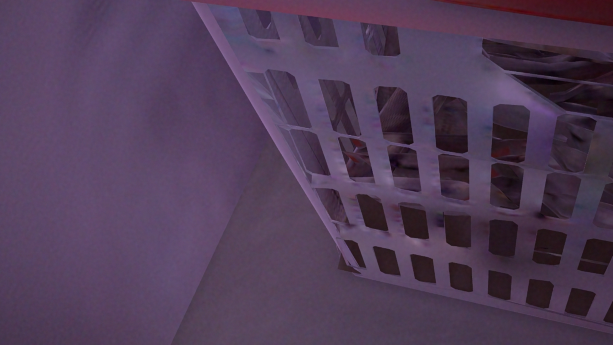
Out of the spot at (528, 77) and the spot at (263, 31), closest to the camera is the spot at (263, 31).
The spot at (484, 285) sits 328 millimetres from the camera.
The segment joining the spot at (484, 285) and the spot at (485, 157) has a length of 108 millimetres.
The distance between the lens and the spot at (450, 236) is 312 millimetres.
